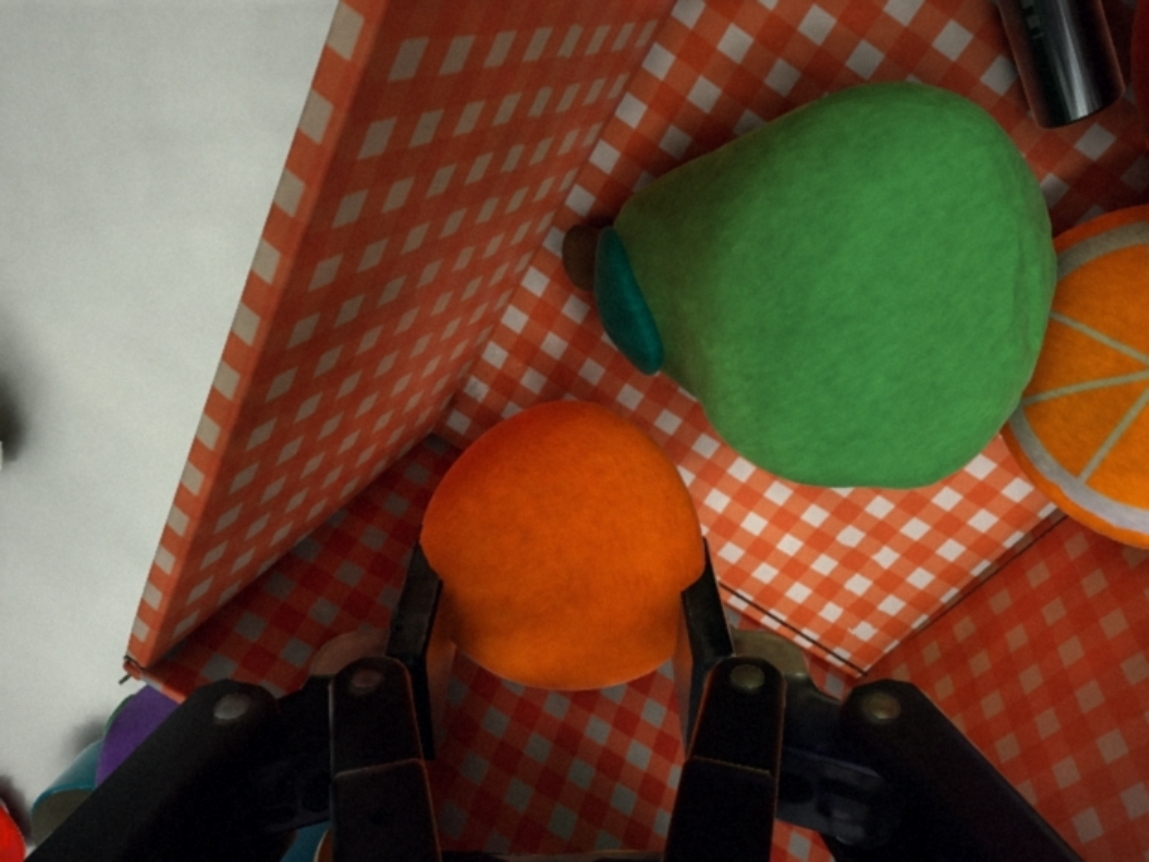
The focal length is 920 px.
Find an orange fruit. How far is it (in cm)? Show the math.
Pixel: (533, 590)
Edge pixels: (521, 411), (608, 686)
Size in pixels = sqrt((608 - 521)**2 + (686 - 411)**2) = 288 px
Actual size ~ 5.3 cm
Depth = focal length * actual size / size in pixels = 920 * 5.3 / 288 = 16.9 cm
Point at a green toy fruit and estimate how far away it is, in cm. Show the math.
Pixel: (868, 288)
Edge pixels: (687, 391), (1042, 194)
Size in pixels = sqrt((1042 - 687)**2 + (391 - 194)**2) = 406 px
Actual size ~ 6.1 cm
Depth = focal length * actual size / size in pixels = 920 * 6.1 / 406 = 13.8 cm
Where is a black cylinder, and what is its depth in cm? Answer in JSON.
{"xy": [1061, 81], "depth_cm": 15.1}
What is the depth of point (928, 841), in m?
0.131
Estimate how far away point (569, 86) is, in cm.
15.4
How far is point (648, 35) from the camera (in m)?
0.170
